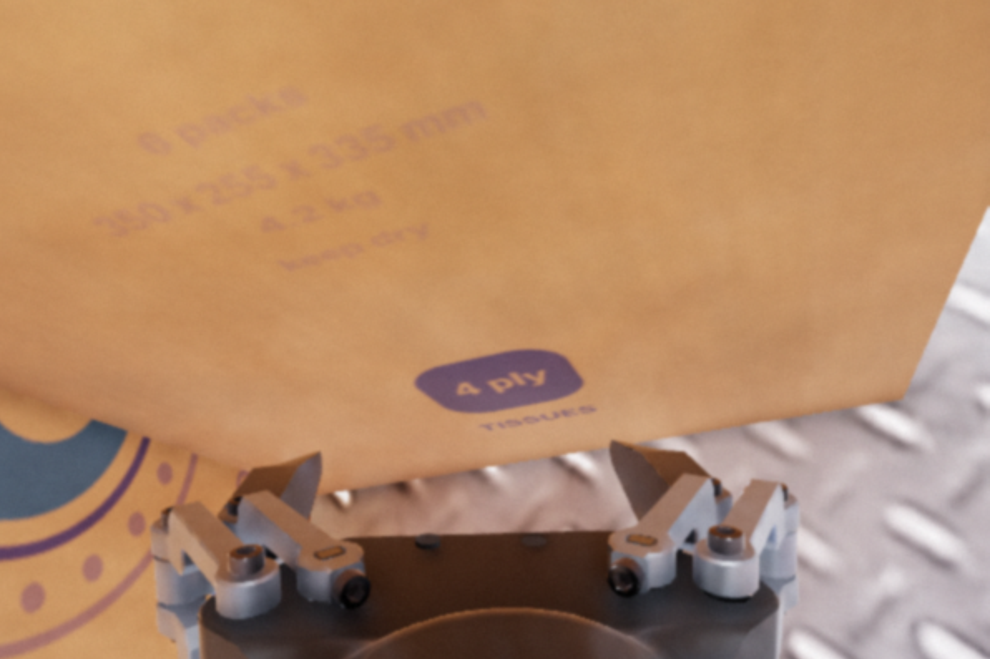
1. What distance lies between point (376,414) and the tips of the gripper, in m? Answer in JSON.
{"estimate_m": 0.041}
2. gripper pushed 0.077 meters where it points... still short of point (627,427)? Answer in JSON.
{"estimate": false}
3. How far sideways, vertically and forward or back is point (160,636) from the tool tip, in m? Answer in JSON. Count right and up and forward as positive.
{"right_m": -0.106, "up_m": -0.072, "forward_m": 0.016}
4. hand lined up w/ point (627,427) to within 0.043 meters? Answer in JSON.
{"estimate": false}
